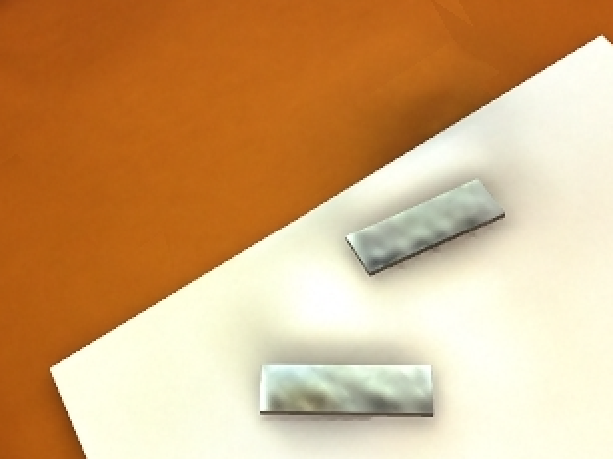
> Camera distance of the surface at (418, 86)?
49.6 cm.
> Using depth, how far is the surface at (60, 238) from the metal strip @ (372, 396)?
16.0 cm.
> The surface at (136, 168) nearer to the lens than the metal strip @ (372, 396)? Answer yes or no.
No.
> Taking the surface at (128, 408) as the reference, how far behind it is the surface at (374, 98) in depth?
9.1 cm.
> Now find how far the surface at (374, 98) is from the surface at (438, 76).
3.0 cm.
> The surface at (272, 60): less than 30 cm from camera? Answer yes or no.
No.
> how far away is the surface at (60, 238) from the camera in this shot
46.8 cm.
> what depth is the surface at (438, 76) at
49.9 cm.
